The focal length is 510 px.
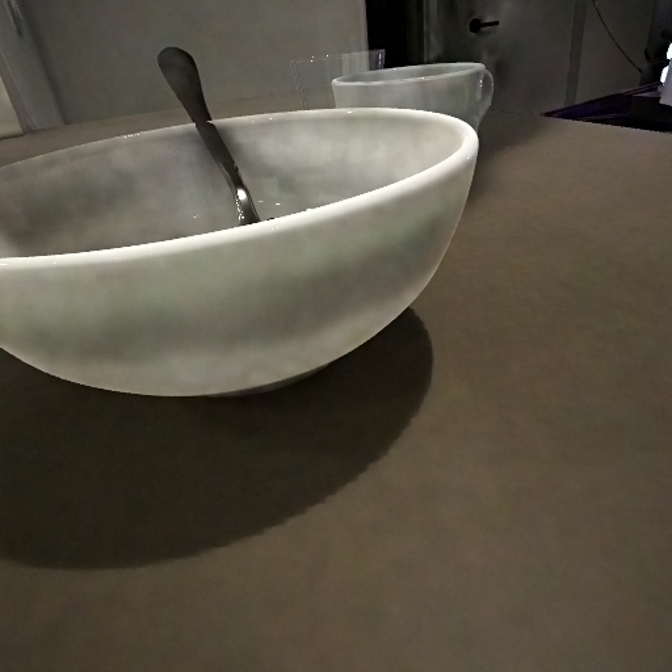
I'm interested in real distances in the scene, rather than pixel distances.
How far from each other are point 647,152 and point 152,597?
42.5 cm

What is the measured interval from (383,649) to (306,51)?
6.101 feet

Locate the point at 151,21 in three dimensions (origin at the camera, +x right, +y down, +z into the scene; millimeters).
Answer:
(-536, -913, 1483)

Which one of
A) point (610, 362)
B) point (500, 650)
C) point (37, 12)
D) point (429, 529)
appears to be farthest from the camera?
point (37, 12)

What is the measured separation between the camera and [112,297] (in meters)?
0.096

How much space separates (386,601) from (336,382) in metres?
0.078

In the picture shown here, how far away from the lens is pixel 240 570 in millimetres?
115

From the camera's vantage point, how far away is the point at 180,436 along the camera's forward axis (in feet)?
0.514

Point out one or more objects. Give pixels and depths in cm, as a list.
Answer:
- spoon (179, 75): 24.7 cm

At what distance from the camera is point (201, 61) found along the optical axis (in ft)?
5.159

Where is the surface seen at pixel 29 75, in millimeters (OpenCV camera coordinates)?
(-679, -578, 1132)

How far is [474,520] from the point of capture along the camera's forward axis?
12.0 centimetres

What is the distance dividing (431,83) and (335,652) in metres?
0.266

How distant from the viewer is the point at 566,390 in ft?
0.513

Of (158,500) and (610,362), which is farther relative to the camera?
(610,362)

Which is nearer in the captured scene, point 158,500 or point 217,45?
point 158,500

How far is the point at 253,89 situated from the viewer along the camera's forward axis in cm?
166.2

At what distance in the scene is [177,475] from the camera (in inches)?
5.61
